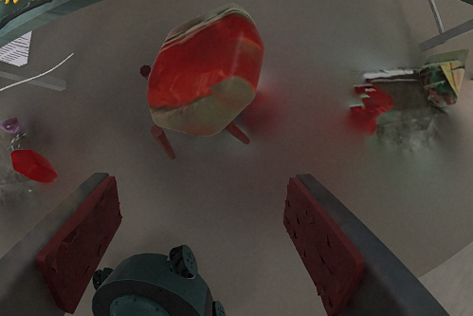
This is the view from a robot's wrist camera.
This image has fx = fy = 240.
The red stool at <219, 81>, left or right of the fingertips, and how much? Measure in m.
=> 0.020 meters right
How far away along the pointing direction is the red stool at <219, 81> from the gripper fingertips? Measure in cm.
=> 28.3 centimeters
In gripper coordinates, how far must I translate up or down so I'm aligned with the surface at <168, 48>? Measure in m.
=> 0.098 meters up
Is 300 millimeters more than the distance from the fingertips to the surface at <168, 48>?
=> No
